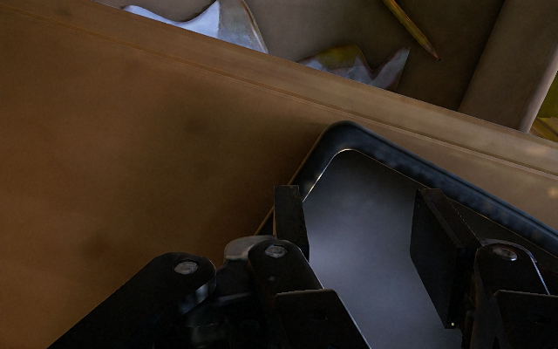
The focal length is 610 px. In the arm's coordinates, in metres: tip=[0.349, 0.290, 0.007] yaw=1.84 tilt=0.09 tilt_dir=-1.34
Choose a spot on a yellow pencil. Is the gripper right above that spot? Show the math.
Yellow pencil: pixel (425, 42)
Spot straight below the gripper: (343, 142)
Offset right in the image: about 0.059 m
Offset up in the image: about 0.016 m
Image right, in the arm's axes = (cos(yaw), sin(yaw)) = (cos(1.84), sin(1.84)) = (-0.266, 0.964)
Image up, in the arm's axes = (-sin(yaw), cos(yaw)) = (-0.964, -0.266)
Move = offset right * image right + offset up * image up = 0.059 * (-0.266, 0.964) + 0.016 * (-0.964, -0.266) = (-0.031, 0.053) m
Goal = tip + move = (0.349, 0.290) + (-0.031, 0.053) = (0.318, 0.343) m
Distance to move = sqrt((-0.031)^2 + 0.053^2) = 0.061 m
Lined up (within 0.02 m)? 0.061 >= 0.02, so no
